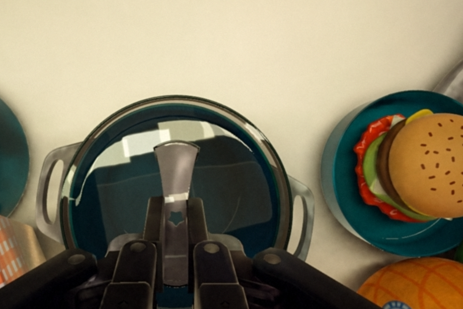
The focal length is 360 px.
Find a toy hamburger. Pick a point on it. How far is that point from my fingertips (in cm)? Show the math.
Where the fingertips would meet: pixel (176, 218), depth ≈ 16.1 cm
Toy hamburger: pixel (414, 160), depth ≈ 20.7 cm
Forward = object depth - fingertip depth = 20.7 - 16.1 = 4.6 cm
Right of the fingertips ≈ 13.9 cm
Down from the fingertips ≈ -2.5 cm
Total distance = √(forward² + right² + down²) = √(4.6² + 13.9² + (-2.5)²) = 14.9 cm
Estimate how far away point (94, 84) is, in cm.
27.2
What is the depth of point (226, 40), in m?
0.271
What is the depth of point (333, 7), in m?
0.271
